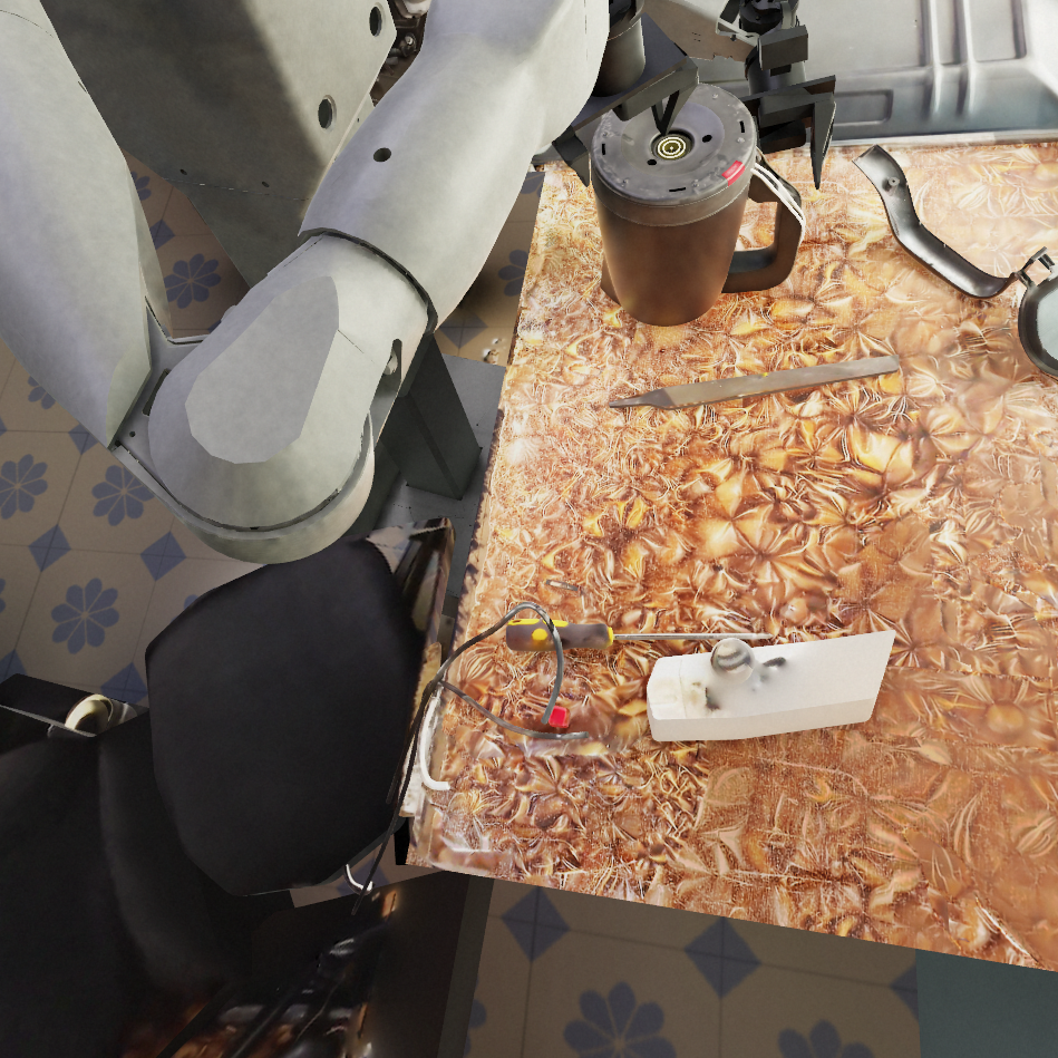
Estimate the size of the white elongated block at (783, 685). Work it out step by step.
Real size ≈ 20.0 cm
Endpoints: (646, 692), (881, 681)
Apparent size = √((881 − 646)² + (692 − 681)²) = 235 px
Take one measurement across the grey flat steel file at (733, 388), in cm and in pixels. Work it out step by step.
Real size ≈ 29.5 cm
Endpoints: (609, 407), (898, 365)
Apparent size = √((898 − 609)² + (407 − 365)²) = 292 px
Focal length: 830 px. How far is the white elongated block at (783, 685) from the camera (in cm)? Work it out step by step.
Depth = focal length × real size / apparent size = 830 × 20.0 / 235 = 70.6 cm
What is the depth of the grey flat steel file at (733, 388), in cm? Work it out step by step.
Depth = focal length × real size / apparent size = 830 × 29.5 / 292 = 83.9 cm
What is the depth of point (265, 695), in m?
1.23
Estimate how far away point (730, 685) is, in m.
0.75
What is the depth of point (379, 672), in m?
1.21
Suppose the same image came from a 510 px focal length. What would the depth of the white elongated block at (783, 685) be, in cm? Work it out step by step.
Depth = focal length × real size / apparent size = 510 × 20.0 / 235 = 43.4 cm
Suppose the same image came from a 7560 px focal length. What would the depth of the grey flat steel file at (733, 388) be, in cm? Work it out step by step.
Depth = focal length × real size / apparent size = 7560 × 29.5 / 292 = 763.8 cm
